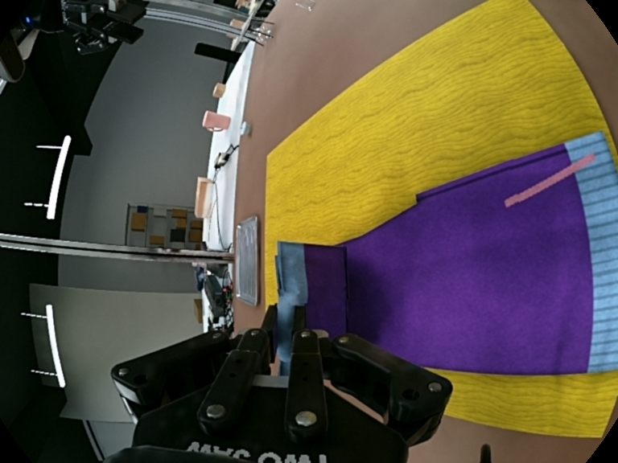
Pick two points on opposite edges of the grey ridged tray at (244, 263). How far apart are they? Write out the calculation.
Physical span ≈ 26.1 cm
Edge pixels: (246, 303), (247, 218)
Span in pixels = √((247 - 246)² + (303 - 218)²) = 85 px
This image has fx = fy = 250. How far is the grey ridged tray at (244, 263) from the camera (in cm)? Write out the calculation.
Depth = focal length × physical span / span in pixels = 250 × 26.1 / 85 = 76.8 cm
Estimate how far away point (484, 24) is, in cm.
12.6
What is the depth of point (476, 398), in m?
0.129
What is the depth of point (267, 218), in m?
0.459
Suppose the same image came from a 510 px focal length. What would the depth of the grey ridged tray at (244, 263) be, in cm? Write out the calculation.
Depth = focal length × physical span / span in pixels = 510 × 26.1 / 85 = 156.6 cm
